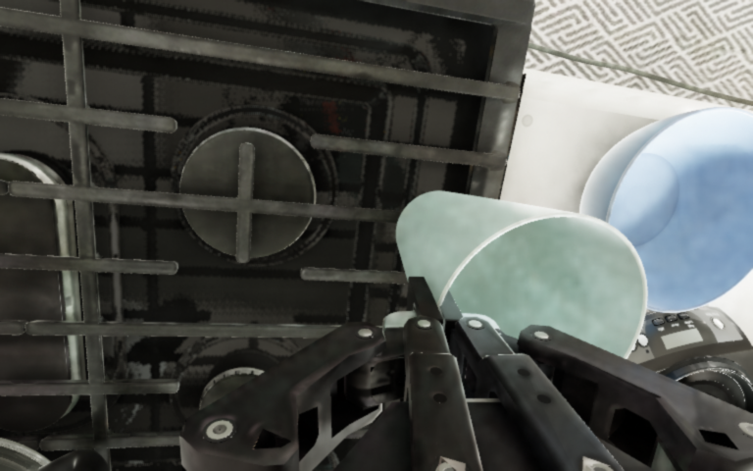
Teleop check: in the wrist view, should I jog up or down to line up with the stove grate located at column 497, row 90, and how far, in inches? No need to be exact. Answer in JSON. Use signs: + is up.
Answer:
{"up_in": 4}
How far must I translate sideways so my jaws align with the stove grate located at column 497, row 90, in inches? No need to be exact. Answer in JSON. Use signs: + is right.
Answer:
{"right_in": 3}
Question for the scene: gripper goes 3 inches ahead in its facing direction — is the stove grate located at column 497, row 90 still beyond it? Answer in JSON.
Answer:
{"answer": true}
